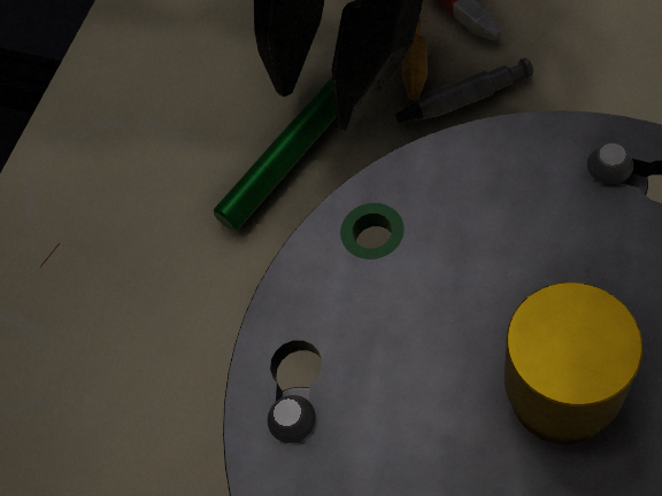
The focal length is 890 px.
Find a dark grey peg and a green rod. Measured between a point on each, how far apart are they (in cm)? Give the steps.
Dark grey peg: pixel (459, 90), depth ≈ 34.3 cm
Green rod: pixel (299, 139), depth ≈ 34.1 cm
Gap across the image ≈ 6.4 cm
Depth gap = 34.3 - 34.1 = 0.2 cm
Total distance = √(gap across the image² + depth gap²) = √(6.4² + 0.2²) = 6.4 cm
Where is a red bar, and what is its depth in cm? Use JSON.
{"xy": [461, 12], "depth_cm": 36.3}
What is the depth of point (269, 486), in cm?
17.2
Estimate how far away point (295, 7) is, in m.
0.320
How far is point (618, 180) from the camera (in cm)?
19.0
